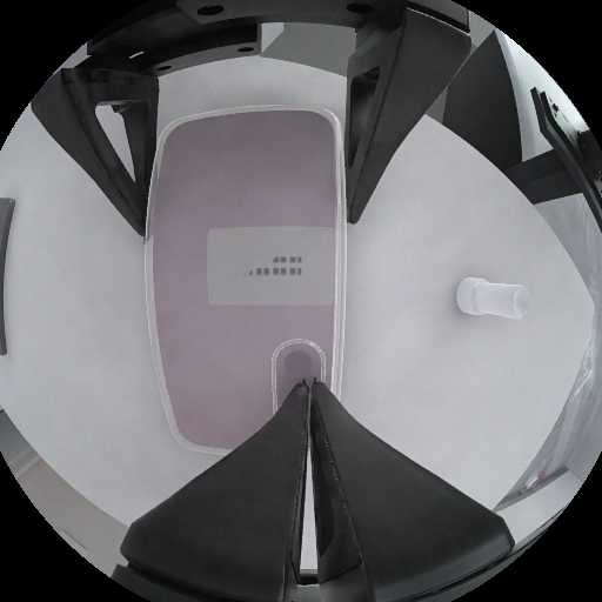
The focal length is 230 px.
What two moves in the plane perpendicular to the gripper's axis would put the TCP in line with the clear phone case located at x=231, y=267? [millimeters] 27 millimeters left; 48 millimeters up
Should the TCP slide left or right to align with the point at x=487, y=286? Right
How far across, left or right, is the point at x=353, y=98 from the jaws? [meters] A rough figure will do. 0.02 meters right
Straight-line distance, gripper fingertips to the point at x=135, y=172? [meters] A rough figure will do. About 0.12 meters
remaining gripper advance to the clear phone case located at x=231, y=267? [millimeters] About 6 millimeters
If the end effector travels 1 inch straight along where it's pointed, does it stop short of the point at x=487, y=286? No
